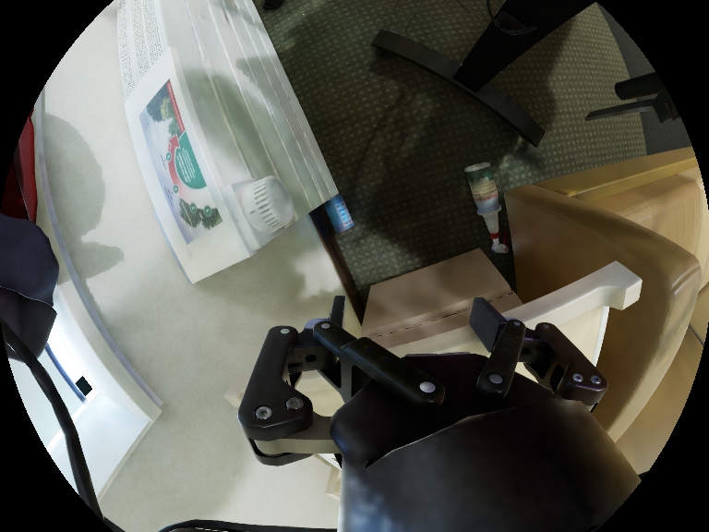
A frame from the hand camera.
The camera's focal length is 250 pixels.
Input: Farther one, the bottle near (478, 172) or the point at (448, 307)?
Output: the bottle near (478, 172)
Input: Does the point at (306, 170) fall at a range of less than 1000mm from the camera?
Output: yep
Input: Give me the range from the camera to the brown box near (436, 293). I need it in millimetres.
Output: approximately 618mm
